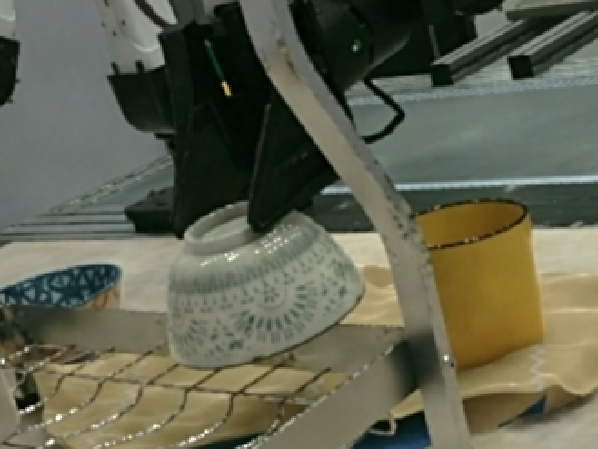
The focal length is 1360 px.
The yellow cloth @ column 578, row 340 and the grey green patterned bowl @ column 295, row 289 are 19.1 cm apart.
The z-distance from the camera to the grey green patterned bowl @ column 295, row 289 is 72.5 cm.
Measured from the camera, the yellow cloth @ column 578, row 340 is 80.4 cm away.
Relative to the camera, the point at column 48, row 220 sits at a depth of 153.3 cm.
